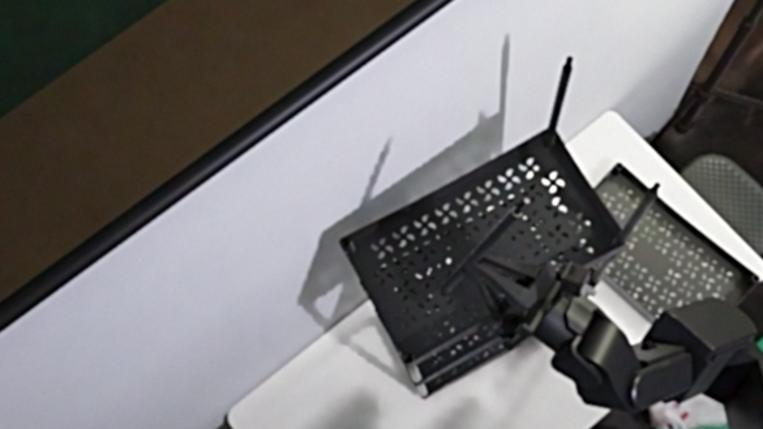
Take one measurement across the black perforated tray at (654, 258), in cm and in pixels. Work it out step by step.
Actual size ≈ 19.8 cm
Edges: (644, 318), (709, 237)
Size in the image = √((709 - 644)² + (318 - 237)²) = 104 px
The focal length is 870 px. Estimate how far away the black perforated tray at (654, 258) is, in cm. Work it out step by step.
Distance = focal length × actual size / size in the image = 870 × 19.8 / 104 = 165.6 cm
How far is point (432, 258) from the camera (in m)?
1.200
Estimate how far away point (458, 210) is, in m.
1.219
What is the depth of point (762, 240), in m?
1.923
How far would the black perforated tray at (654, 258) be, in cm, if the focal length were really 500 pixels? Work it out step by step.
Distance = focal length × actual size / size in the image = 500 × 19.8 / 104 = 95.2 cm
